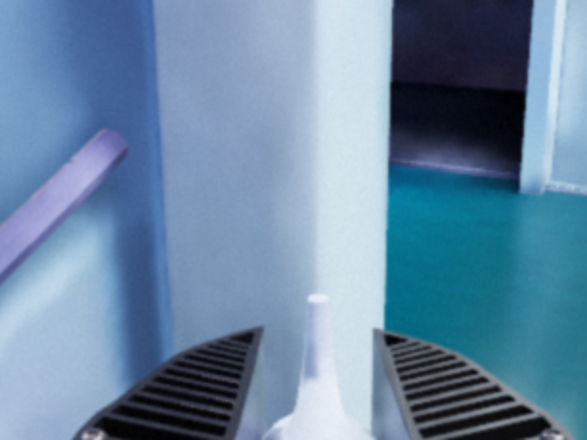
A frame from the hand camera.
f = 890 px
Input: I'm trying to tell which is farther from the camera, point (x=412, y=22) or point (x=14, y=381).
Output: That would be point (x=412, y=22).
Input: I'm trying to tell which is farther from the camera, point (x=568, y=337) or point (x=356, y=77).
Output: That would be point (x=568, y=337).
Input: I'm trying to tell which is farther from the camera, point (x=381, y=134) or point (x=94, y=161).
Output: That would be point (x=381, y=134).
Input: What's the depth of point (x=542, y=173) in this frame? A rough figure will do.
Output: It's roughly 0.58 metres from the lens.
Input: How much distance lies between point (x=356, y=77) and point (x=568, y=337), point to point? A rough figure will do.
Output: Roughly 0.24 metres.
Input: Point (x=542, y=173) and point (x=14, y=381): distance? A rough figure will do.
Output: roughly 0.47 metres
